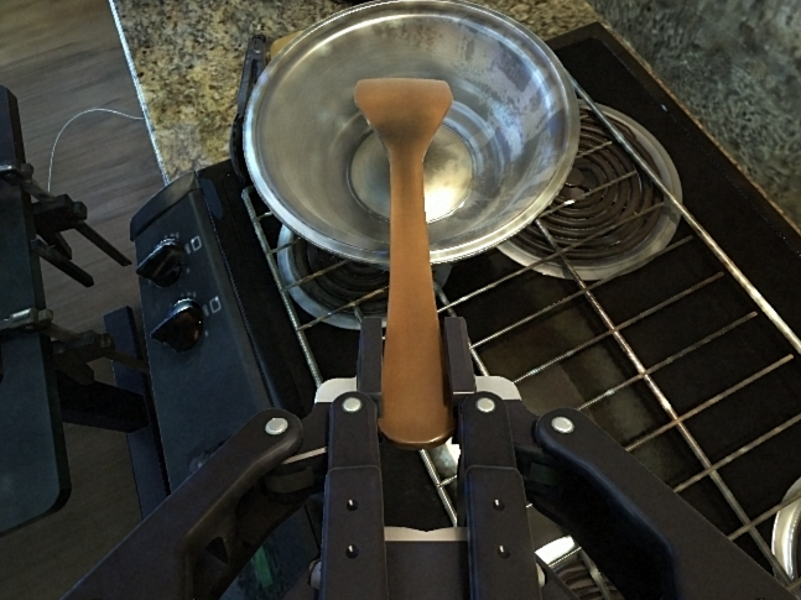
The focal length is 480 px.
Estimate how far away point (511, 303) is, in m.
0.472
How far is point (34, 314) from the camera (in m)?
0.503
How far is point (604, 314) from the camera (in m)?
0.444
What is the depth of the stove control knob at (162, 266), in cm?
53.1
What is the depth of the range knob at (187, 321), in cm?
47.0
